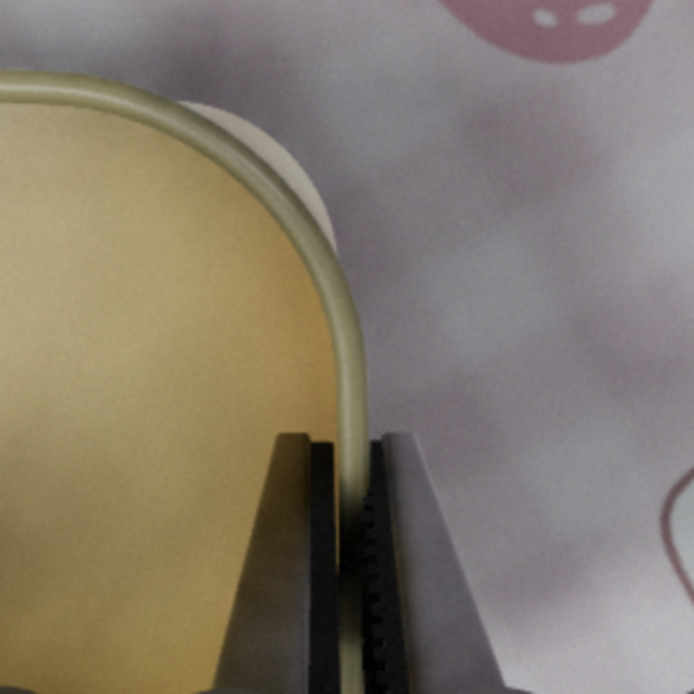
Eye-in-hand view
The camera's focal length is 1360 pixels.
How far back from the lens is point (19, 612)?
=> approximately 222 millimetres
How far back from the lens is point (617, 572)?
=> approximately 263 millimetres
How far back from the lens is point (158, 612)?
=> approximately 217 millimetres
